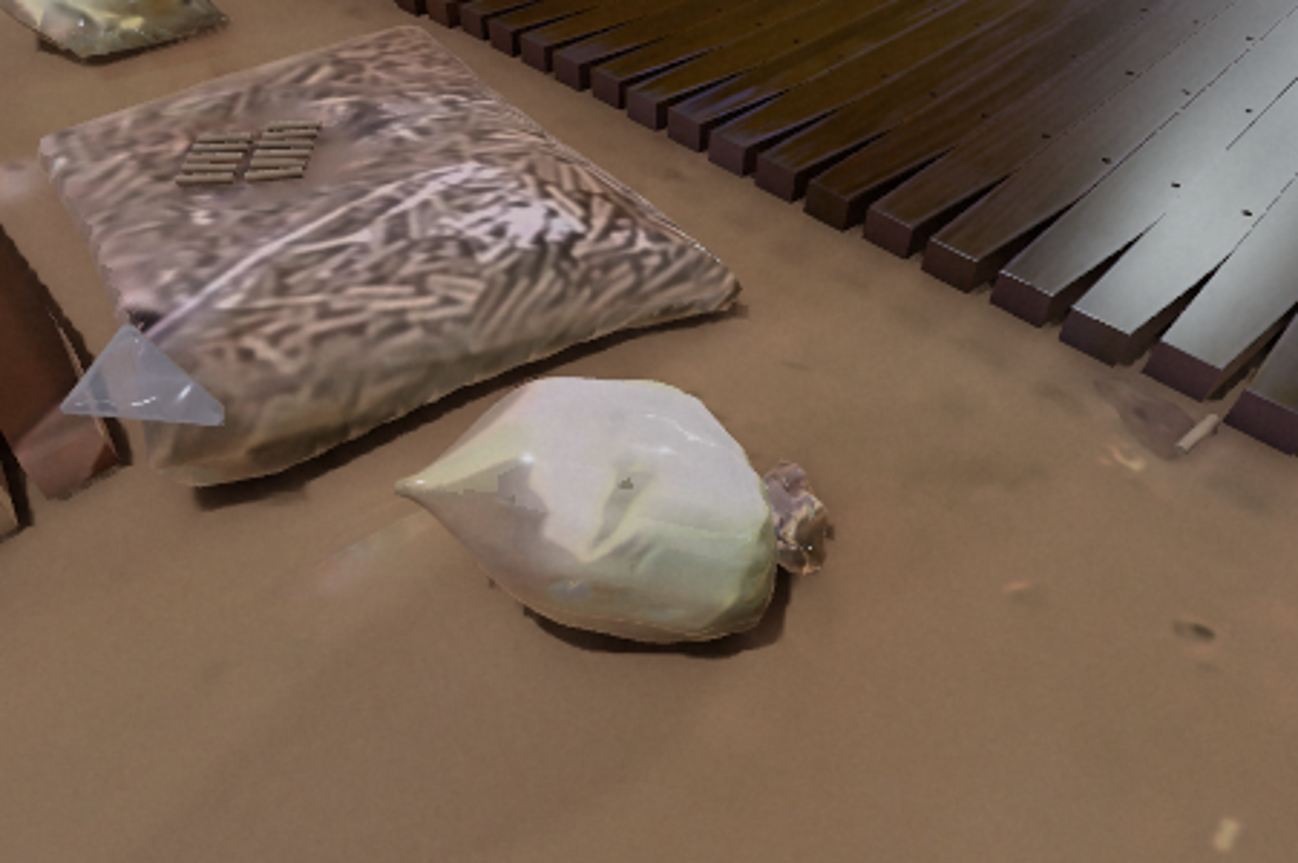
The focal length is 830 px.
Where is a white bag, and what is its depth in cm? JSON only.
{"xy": [594, 513], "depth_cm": 26.0}
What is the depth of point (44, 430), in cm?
34.8
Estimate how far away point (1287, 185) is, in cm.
48.7
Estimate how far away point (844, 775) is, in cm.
27.0
